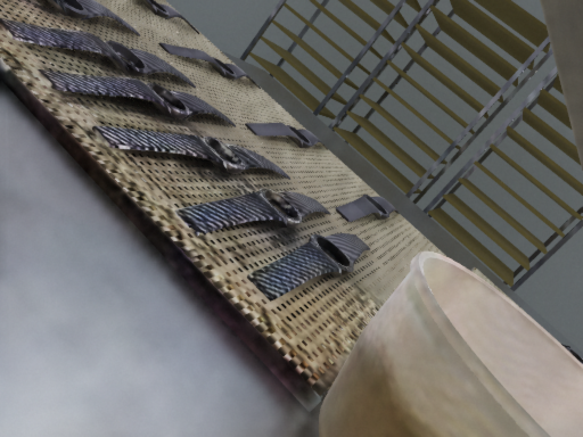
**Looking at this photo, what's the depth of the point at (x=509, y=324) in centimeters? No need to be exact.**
27 cm

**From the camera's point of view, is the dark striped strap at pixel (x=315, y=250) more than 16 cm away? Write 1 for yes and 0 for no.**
1

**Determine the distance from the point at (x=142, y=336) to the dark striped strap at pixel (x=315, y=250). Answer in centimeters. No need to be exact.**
16 cm

